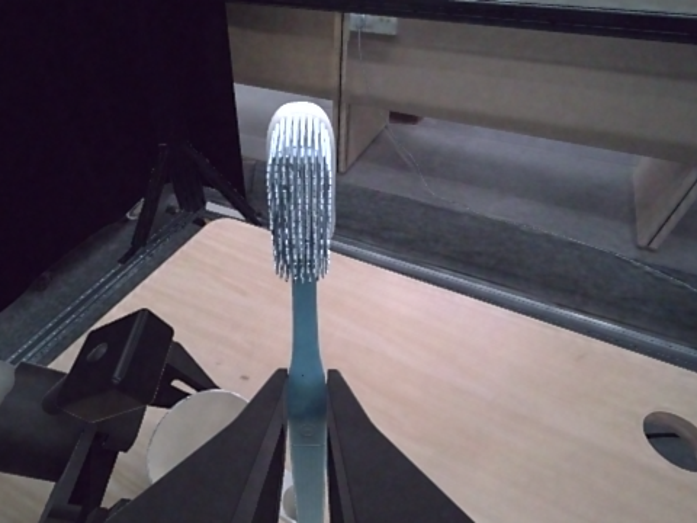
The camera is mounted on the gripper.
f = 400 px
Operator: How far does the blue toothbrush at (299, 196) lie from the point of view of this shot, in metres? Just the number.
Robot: 0.060
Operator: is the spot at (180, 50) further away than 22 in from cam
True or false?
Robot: true
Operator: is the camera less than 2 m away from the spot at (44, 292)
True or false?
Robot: true
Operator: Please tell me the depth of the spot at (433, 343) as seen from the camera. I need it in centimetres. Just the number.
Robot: 42.5
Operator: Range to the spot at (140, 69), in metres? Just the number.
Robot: 1.185
